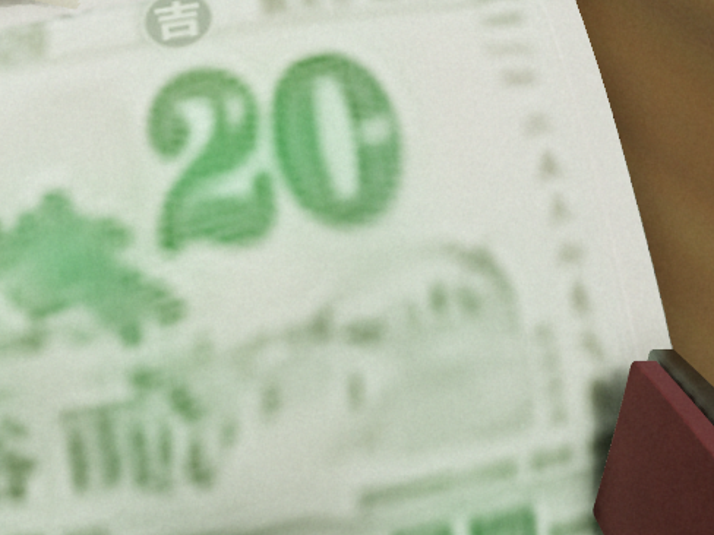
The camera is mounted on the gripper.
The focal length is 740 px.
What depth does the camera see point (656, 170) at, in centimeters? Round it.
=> around 13 cm
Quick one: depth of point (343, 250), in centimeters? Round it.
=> around 10 cm
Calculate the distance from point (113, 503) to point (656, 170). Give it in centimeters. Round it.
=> around 11 cm
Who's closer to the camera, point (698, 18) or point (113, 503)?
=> point (113, 503)
